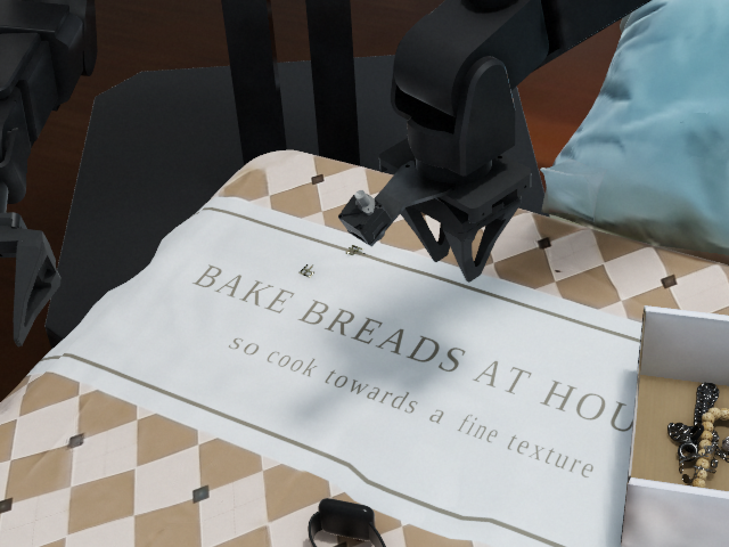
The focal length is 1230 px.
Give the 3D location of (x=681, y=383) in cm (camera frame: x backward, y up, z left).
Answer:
(-100.3, -9.0, -25.9)

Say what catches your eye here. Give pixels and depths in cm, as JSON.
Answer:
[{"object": "speckled bead bracelet", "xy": [707, 422], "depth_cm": 95.0}, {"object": "black smartwatch", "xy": [343, 523], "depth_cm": 89.0}]

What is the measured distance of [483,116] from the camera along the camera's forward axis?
2.800ft

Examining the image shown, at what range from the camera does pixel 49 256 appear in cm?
99.9

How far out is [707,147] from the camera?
1.076m

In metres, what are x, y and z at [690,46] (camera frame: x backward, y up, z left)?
(-1.108, 0.205, -0.294)

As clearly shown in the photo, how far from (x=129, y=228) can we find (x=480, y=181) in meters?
0.746

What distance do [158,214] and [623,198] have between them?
65.5 centimetres

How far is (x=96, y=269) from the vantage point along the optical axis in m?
1.483

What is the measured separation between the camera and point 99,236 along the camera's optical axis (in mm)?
1531

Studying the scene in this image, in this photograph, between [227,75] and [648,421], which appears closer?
[648,421]

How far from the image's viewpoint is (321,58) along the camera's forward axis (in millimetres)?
1431

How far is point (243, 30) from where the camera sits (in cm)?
140.2

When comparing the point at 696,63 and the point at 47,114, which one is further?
the point at 47,114

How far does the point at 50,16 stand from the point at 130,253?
1.172ft

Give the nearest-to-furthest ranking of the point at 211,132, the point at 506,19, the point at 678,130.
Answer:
the point at 506,19 < the point at 678,130 < the point at 211,132

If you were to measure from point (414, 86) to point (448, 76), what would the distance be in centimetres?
3.6

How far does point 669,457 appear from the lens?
0.945 metres
